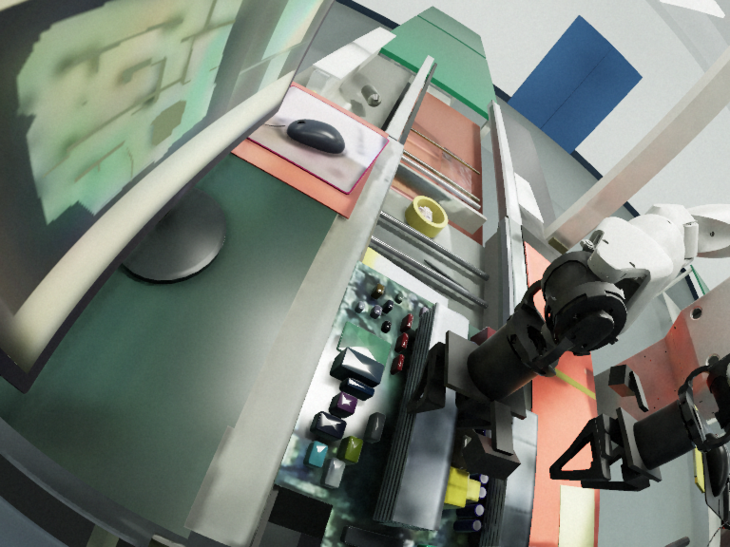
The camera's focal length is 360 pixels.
nearer item, point column 386, row 338 vs the computer mouse at column 305, row 129: Point column 386, row 338
point column 685, row 221 camera range: 0.417 m
point column 25, row 408-to-point column 589, row 449 depth gap: 0.331 m
distance from camera to point column 496, row 275: 0.817 m
estimated depth of point column 495, row 277: 0.817 m
camera range to point column 225, row 333: 0.385 m
